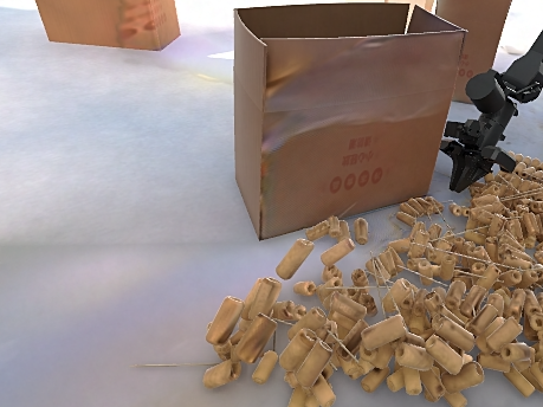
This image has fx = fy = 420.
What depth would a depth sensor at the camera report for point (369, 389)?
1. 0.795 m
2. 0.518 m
2

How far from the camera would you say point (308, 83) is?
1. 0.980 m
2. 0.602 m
2

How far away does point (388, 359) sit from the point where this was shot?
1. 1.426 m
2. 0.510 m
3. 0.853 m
2

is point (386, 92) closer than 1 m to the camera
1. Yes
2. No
1

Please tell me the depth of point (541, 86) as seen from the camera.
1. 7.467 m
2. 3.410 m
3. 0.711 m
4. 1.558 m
3

